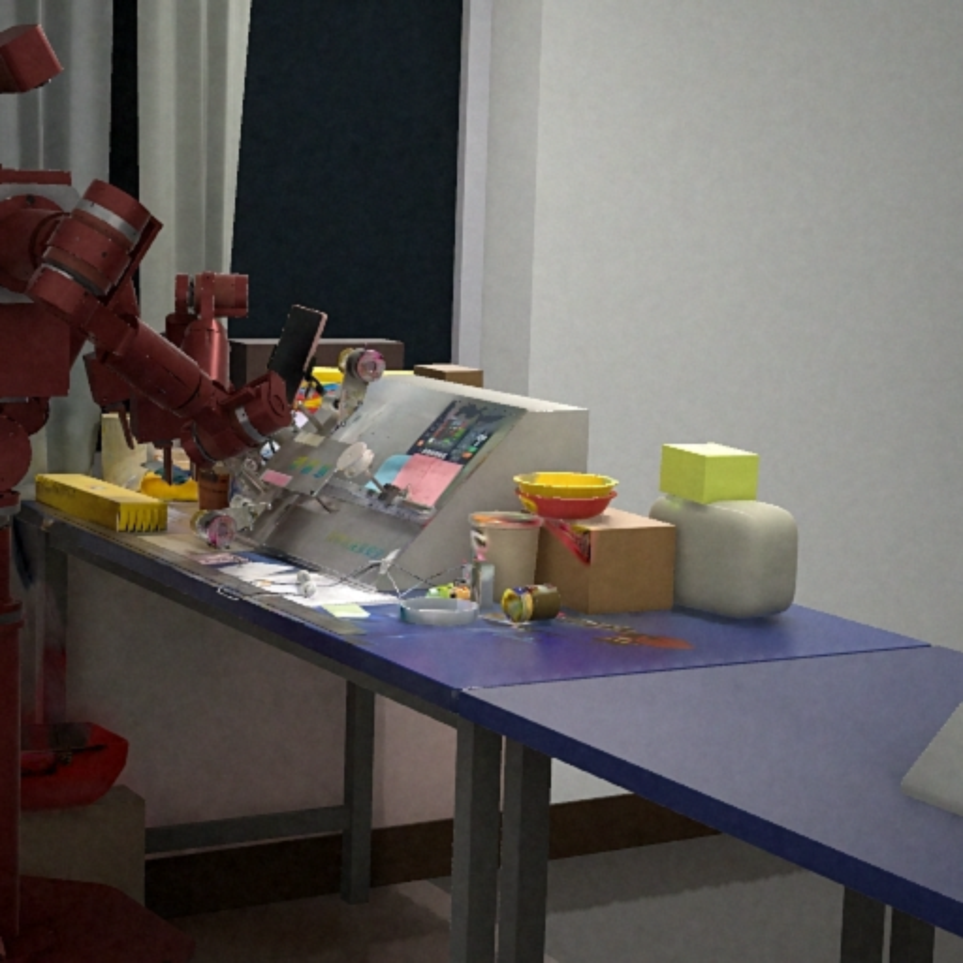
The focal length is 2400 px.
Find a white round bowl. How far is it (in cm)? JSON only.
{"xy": [418, 612], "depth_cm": 304.3}
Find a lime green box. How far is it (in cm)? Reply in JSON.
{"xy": [694, 471], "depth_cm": 317.7}
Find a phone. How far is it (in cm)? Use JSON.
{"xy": [286, 365], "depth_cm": 376.0}
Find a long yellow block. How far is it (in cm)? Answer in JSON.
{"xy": [55, 489], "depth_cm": 387.0}
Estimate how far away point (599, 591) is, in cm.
314.5
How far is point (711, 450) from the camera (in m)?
3.209
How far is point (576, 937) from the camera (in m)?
4.207
